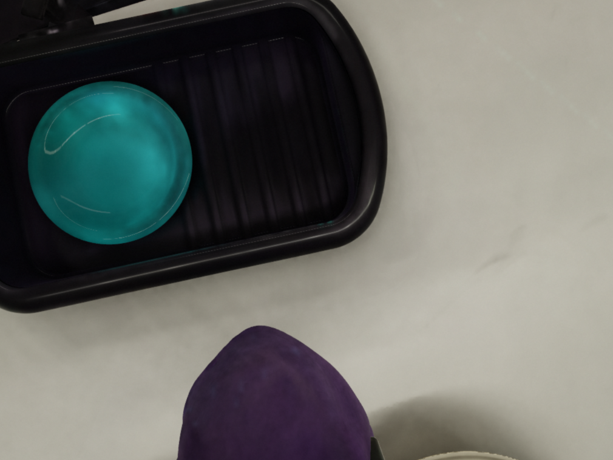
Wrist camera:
The camera is separated from the teal plate at (100, 134) by 20.4 centimetres.
In this image, the depth of pixel (176, 121) is roughly 19.5 centimetres.
The distance between the lens and pixel (575, 388) is 21.9 centimetres.
Straight-line distance, pixel (79, 188) to the teal plate at (100, 134): 3.7 centimetres.
Looking through the camera, pixel (484, 312) is about 21.7 centimetres away.
Seen from the camera, pixel (399, 431) lies at a depth of 21.8 centimetres.
